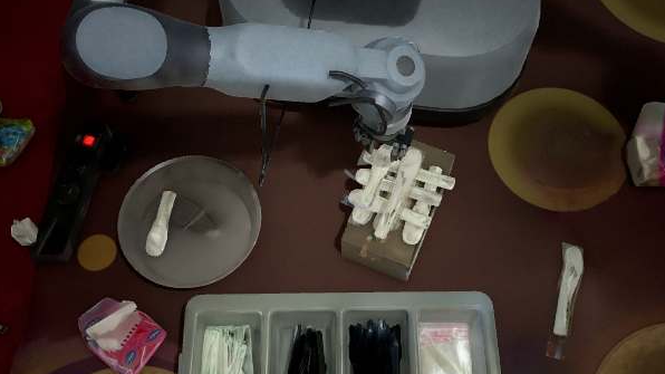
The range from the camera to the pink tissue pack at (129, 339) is 4.3 ft.
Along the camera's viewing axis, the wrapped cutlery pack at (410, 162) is 4.4 ft out.
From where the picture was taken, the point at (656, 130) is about 4.7 ft away.
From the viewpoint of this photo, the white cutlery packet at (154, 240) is 4.6 ft away.
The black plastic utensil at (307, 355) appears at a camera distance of 4.2 ft.
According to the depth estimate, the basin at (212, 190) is 4.8 ft from the camera.
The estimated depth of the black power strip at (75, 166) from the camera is 4.7 ft.
